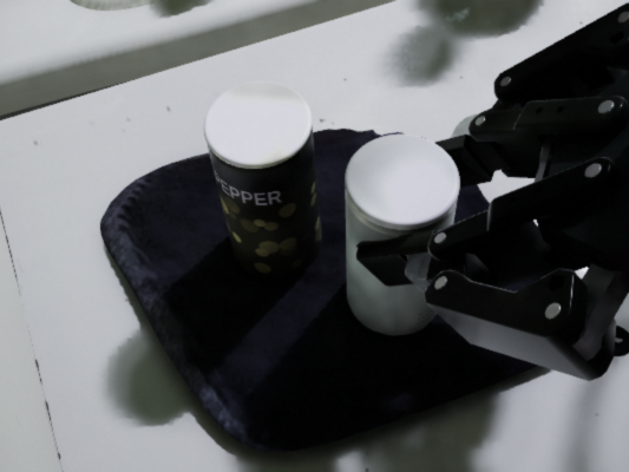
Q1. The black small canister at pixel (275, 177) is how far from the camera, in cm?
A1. 35.8 cm

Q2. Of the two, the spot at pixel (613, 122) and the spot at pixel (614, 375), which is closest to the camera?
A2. the spot at pixel (613, 122)

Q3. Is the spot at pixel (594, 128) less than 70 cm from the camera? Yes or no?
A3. yes

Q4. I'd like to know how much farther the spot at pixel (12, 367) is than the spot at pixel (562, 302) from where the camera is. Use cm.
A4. 13.1 cm

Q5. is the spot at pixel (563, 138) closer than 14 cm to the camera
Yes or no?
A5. no

